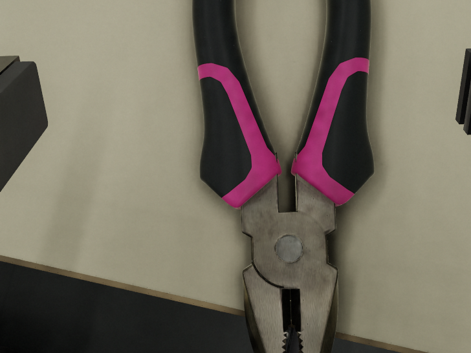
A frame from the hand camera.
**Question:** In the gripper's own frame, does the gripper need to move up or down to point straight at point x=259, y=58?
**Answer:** To aim directly at point x=259, y=58, the end effector must shift, in its own frame, down.

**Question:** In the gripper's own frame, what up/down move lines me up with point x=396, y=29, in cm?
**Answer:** The up/down offset of point x=396, y=29 from the tool axis, in the gripper frame, is 1.5 cm down.

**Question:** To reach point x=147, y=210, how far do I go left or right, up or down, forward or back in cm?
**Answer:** Relative to the gripper's fingertips, point x=147, y=210 is positioned 3.2 cm left, 6.4 cm down and 6.3 cm forward.

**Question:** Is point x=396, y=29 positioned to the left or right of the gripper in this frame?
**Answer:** In this image, point x=396, y=29 sits on the gripper's right.

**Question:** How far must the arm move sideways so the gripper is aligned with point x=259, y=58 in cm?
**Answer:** To be in line with point x=259, y=58, the fingertips should slide 0.3 cm right.

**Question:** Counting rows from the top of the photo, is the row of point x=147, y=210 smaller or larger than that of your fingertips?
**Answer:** The row number is larger for point x=147, y=210.

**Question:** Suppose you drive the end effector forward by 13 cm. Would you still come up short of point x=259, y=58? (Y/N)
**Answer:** N

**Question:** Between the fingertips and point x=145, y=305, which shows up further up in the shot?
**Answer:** In the shot, the fingertips appear further up.

